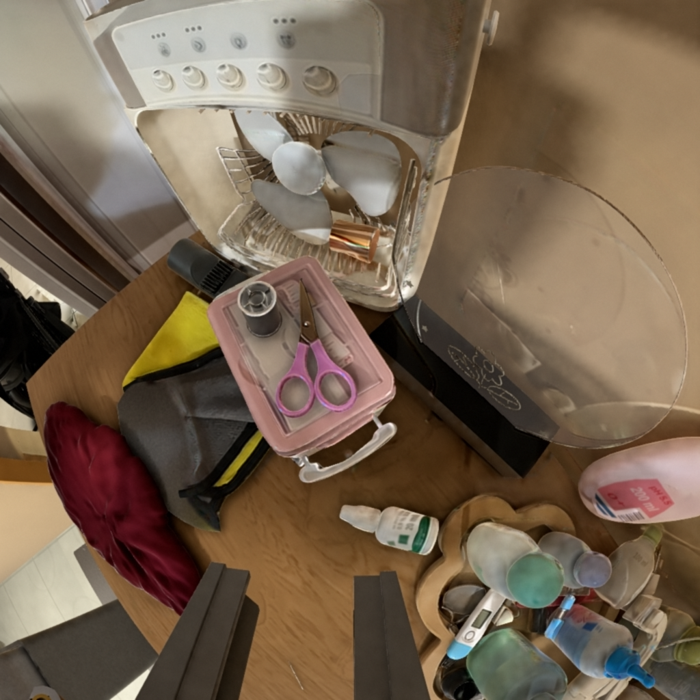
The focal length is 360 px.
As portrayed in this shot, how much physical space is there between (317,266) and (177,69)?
0.550 feet

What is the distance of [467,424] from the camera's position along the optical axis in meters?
0.250

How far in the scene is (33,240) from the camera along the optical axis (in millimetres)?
341

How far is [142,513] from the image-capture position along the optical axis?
24.7 cm

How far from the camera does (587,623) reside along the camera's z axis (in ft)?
0.586

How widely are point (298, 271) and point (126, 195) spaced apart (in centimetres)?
35.9

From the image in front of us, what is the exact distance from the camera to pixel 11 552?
89.7 cm

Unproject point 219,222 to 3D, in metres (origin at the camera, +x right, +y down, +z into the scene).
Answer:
(-0.133, -0.130, 0.330)

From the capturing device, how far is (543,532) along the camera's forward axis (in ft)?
0.831

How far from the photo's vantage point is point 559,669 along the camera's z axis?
148 mm

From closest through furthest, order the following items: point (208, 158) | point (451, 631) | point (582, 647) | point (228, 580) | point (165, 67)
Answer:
point (228, 580) → point (165, 67) → point (582, 647) → point (451, 631) → point (208, 158)

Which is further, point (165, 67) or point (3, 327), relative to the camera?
point (3, 327)

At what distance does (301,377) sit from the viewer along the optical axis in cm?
22.3

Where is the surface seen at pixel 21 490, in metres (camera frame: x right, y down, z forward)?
(-1.014, 0.433, 0.701)

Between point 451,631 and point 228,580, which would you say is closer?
point 228,580

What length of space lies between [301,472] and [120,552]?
0.192 m

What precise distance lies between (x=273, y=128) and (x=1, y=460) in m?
1.137
